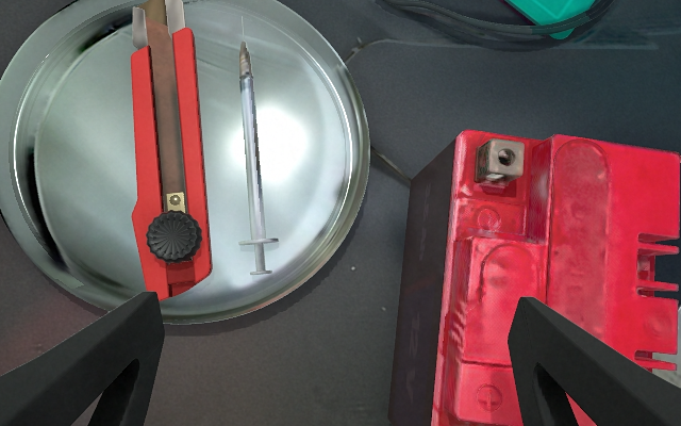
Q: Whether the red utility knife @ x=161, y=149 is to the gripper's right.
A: No
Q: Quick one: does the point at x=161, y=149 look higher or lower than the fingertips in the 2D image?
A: Higher
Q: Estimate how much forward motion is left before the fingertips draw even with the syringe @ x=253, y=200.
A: 104 millimeters
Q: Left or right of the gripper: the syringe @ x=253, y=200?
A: Left
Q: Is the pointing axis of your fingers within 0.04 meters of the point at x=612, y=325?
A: No
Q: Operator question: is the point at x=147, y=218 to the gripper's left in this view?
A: Yes
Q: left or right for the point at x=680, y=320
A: Right
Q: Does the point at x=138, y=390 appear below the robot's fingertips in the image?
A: Yes
